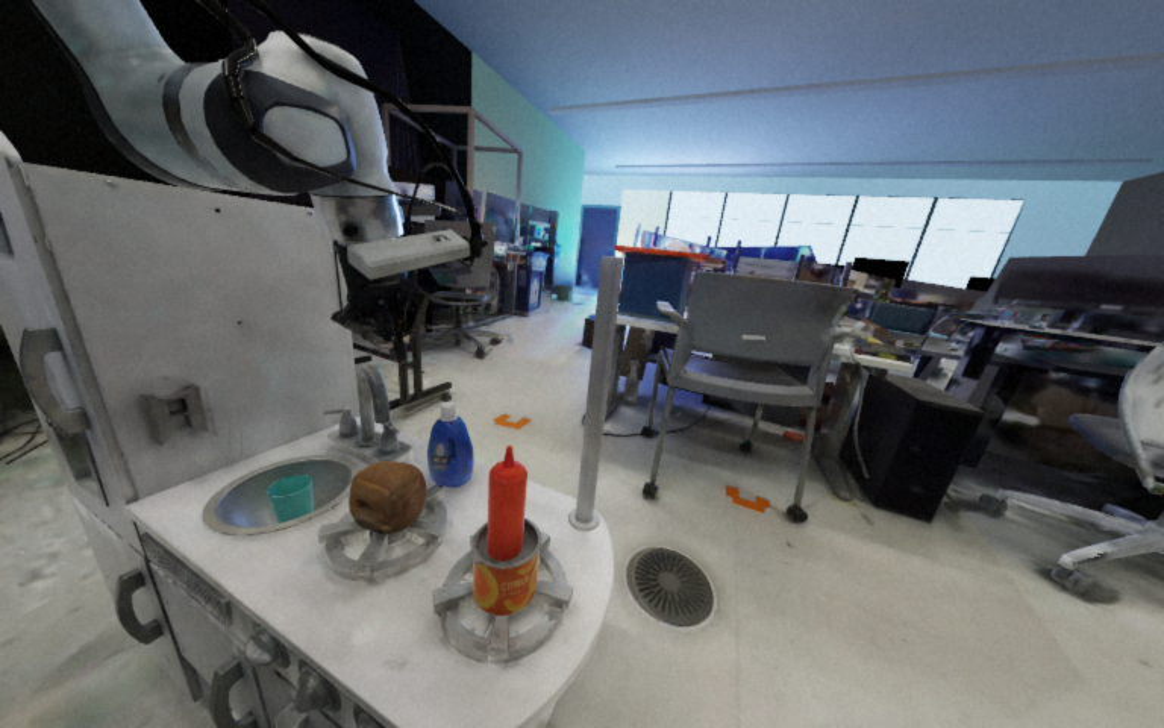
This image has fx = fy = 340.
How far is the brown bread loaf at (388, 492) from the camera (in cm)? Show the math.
Physical size ≈ 7.9 cm
Edges: (388, 461), (388, 533)
Size in the image = 533 - 461 = 72 px
Depth = focal length × physical size / size in the image = 340 × 7.9 / 72 = 37.3 cm
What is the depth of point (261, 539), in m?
0.396
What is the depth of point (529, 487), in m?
0.532
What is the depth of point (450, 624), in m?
0.317
